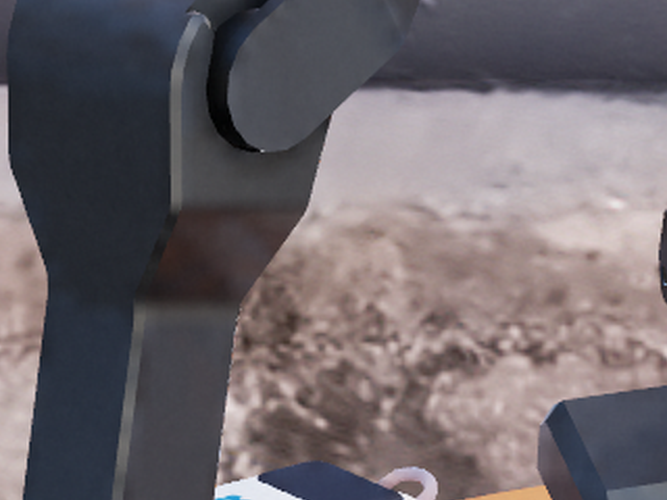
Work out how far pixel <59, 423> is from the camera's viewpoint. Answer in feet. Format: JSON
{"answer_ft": 5.3}
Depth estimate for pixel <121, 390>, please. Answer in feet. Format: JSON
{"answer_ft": 5.2}
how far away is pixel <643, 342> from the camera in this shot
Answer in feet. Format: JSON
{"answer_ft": 8.5}
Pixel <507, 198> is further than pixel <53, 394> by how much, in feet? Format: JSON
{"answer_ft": 3.4}
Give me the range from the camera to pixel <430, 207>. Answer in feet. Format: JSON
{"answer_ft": 8.7}
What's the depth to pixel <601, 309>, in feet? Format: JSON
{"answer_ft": 8.5}
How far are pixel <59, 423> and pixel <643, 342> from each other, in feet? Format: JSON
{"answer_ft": 3.3}
